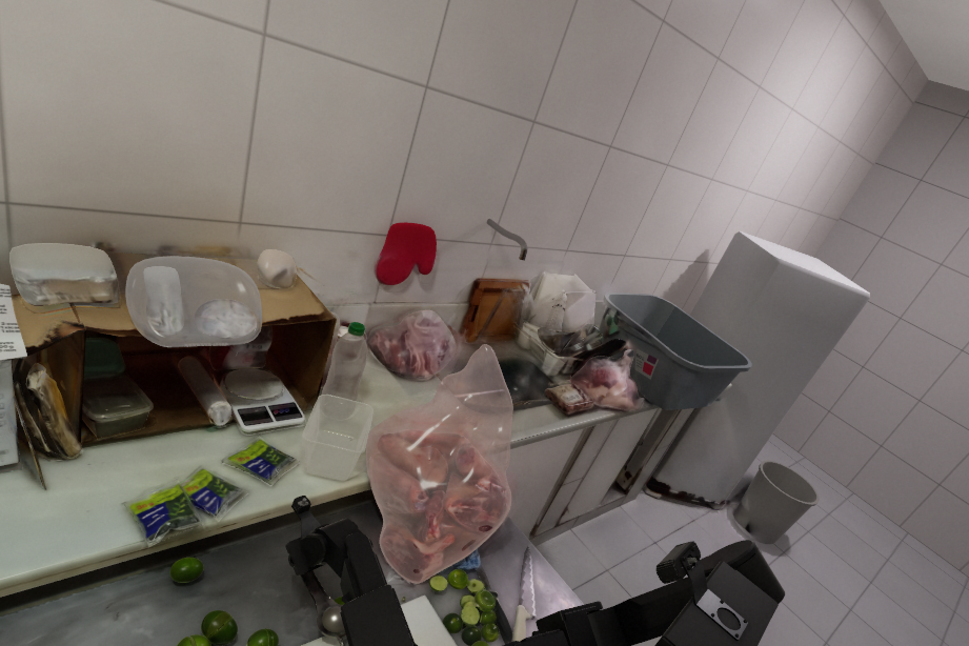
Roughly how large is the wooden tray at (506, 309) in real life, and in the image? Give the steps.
Real size ~ 24.5 cm
Edge pixels: (494, 341), (501, 281)
Size in pixels = sqrt((501 - 494)**2 + (341 - 281)**2) = 60 px
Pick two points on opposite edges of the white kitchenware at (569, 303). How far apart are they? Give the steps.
Real size ~ 29.5 cm
Edge pixels: (528, 300), (595, 305)
Size in pixels = sqrt((595 - 528)**2 + (305 - 300)**2) = 67 px
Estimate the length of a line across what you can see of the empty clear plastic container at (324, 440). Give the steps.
Real size ~ 14.3 cm
Edge pixels: (304, 430), (366, 445)
Size in pixels = sqrt((366 - 304)**2 + (445 - 430)**2) = 64 px
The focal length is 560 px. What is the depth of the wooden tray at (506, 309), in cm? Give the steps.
Depth = focal length * real size / size in pixels = 560 * 24.5 / 60 = 228.7 cm
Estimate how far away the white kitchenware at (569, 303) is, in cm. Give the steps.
Depth = focal length * real size / size in pixels = 560 * 29.5 / 67 = 246.6 cm
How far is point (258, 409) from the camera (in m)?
1.39
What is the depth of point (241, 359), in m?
1.47
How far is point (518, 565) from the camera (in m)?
1.45
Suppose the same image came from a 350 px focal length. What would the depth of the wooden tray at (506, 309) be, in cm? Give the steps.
Depth = focal length * real size / size in pixels = 350 * 24.5 / 60 = 142.9 cm
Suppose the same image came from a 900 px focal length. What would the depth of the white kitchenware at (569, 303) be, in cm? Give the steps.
Depth = focal length * real size / size in pixels = 900 * 29.5 / 67 = 396.3 cm
